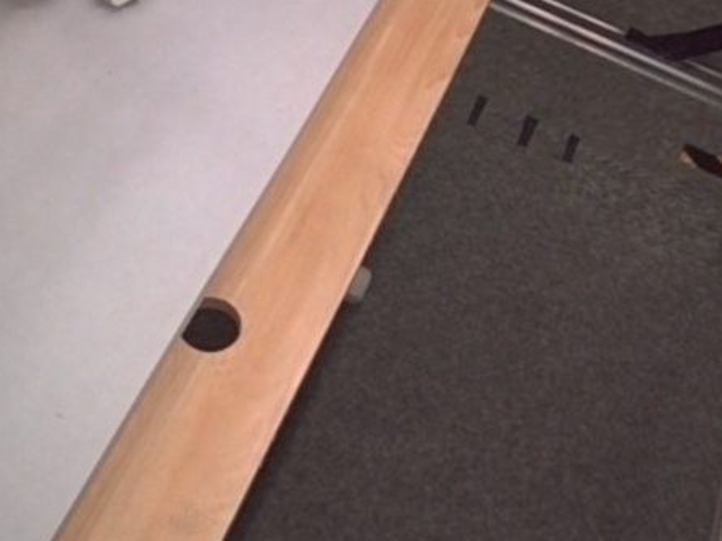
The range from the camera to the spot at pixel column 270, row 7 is 1.011 meters.
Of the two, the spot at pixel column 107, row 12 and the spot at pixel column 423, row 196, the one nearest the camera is the spot at pixel column 107, row 12.
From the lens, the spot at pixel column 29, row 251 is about 0.826 meters away.
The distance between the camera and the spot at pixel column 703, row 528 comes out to 1.487 meters.
